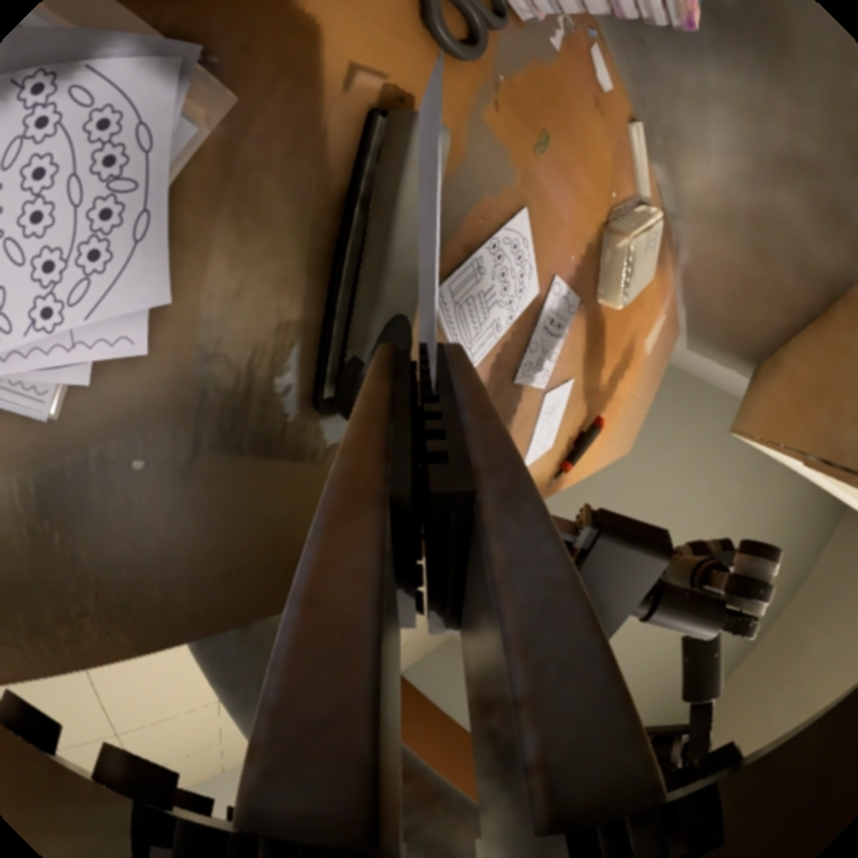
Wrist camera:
With respect to the gripper tips, the lateral displacement of the grey handled scissors at <431, 15> is 0.4 in to the right.
The remaining forward travel before the fingers are even with the grey handled scissors at <431, 15> is 6.2 in.
Per the wrist feed, pointing the jaws at the grey handled scissors at <431, 15> needs a move up.
